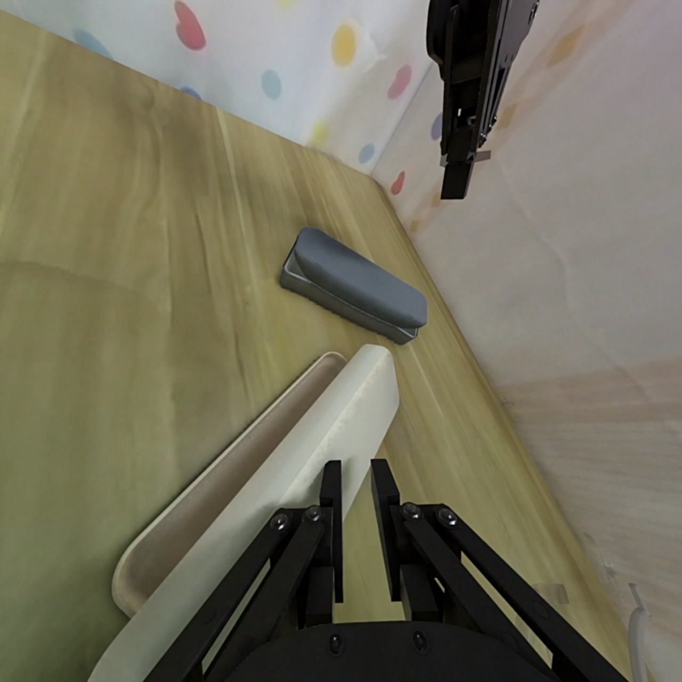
[INFO] the grey glasses case at (312,268) long side (inches): 6
[INFO] measured depth of the grey glasses case at (312,268) (inches): 7
